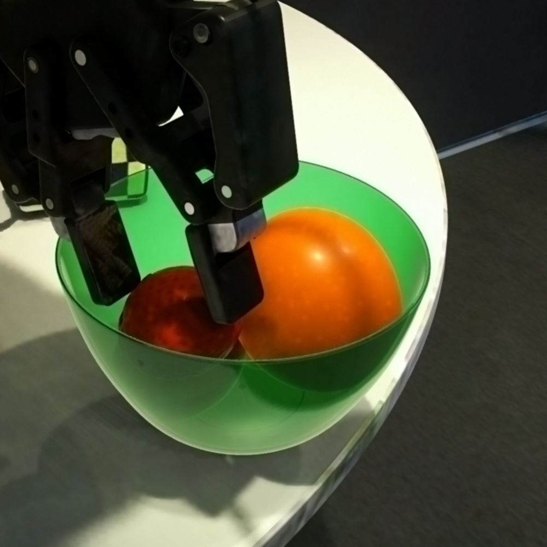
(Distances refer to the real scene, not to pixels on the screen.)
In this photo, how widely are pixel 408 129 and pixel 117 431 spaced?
349 millimetres

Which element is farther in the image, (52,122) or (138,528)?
(138,528)

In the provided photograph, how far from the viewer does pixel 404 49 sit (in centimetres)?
192.4

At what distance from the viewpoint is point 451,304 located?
1695 mm

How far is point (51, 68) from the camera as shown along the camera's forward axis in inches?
11.32

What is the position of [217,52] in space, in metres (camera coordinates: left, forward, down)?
(0.015, 0.243, -0.061)

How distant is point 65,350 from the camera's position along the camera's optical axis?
0.430 meters

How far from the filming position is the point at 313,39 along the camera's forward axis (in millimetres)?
777

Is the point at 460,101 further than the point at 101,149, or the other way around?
the point at 460,101

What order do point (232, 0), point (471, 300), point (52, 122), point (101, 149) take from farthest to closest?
point (471, 300)
point (101, 149)
point (52, 122)
point (232, 0)

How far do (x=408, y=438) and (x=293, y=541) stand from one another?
0.276m

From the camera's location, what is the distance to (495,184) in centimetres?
207.8

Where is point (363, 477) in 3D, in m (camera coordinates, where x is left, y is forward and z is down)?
(-0.137, 1.338, 0.310)

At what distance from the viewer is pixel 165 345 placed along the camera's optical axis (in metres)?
0.311

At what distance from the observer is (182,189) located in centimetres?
27.7

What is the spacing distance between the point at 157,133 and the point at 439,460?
3.888 feet

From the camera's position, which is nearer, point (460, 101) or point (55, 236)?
point (55, 236)

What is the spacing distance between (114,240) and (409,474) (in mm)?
1088

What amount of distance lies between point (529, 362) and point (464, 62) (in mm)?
825

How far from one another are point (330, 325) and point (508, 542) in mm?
1049

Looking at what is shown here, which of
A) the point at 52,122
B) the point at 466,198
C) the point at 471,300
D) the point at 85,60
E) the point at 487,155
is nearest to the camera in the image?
the point at 85,60

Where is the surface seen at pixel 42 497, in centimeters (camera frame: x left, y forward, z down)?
(9.4, 35.7, 9.1)

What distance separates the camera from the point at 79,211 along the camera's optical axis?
0.330 m
